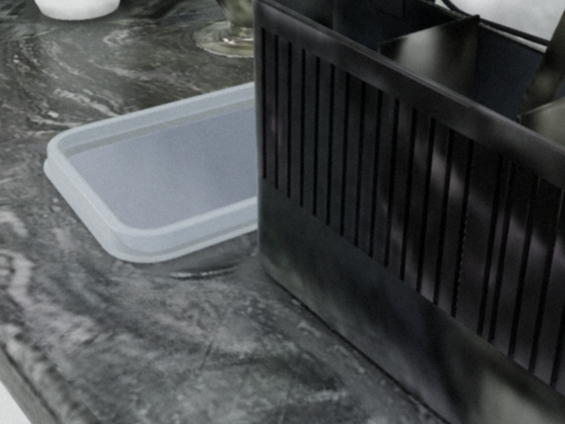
[INFO] estimated depth of the cutlery caddy located at (399, 253): 37 cm
[INFO] estimated depth of the plastic tub lid located at (166, 191): 57 cm
[INFO] estimated depth of pixel (53, 263): 51 cm
[INFO] estimated depth of pixel (370, 8): 42 cm
[INFO] estimated depth of pixel (311, 141): 40 cm
[INFO] estimated depth of pixel (386, 285): 39 cm
[INFO] nearer item, pixel (478, 110) vs pixel (100, 405): pixel (478, 110)
